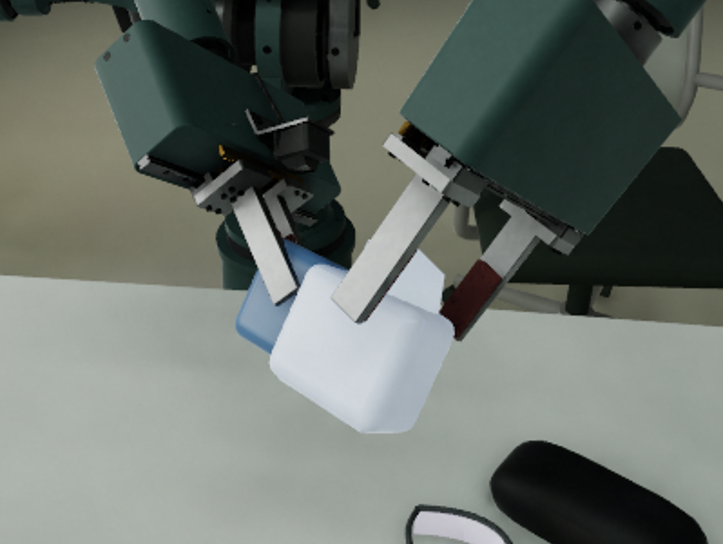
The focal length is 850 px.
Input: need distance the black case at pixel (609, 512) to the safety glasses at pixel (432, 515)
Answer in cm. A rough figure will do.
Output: 11
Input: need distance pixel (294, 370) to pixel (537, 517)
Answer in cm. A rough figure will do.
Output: 20
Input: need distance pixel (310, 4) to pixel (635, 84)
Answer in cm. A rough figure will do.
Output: 49
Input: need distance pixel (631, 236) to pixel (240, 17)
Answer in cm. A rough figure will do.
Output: 88
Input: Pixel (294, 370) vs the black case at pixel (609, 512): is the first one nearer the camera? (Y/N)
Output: Y
